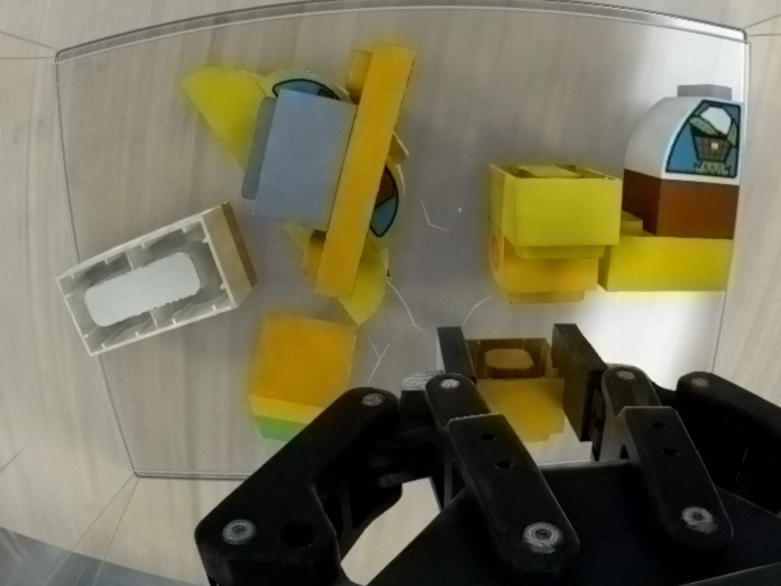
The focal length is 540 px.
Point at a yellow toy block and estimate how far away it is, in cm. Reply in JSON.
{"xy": [576, 209], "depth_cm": 14.5}
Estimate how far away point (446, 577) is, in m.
0.074
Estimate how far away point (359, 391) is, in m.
0.123
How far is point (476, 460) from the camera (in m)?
0.090
